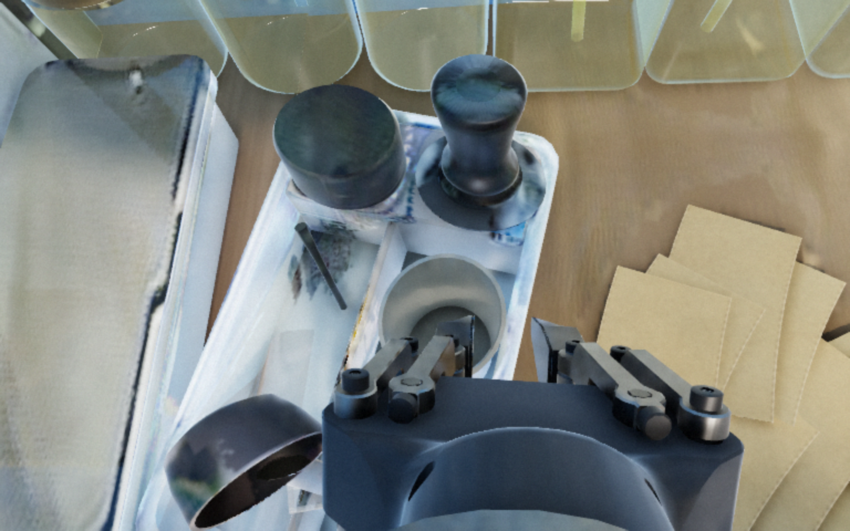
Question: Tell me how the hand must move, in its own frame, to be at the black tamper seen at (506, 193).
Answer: 0.2 centimetres to the right, 5.3 centimetres up and 4.6 centimetres forward

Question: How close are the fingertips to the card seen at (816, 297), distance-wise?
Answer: 18.5 centimetres

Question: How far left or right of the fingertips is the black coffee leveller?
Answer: 7.9 centimetres to the left

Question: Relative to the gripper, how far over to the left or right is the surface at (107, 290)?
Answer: 19.2 centimetres to the left

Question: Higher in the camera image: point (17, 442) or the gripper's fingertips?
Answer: the gripper's fingertips

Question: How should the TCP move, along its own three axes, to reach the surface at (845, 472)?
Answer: 16.1 centimetres to the right, 7.4 centimetres down and 2.0 centimetres forward

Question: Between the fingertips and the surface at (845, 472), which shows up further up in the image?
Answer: the fingertips

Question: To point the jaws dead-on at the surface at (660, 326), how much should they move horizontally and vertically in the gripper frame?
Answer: 8.8 centimetres to the right and 2.0 centimetres down

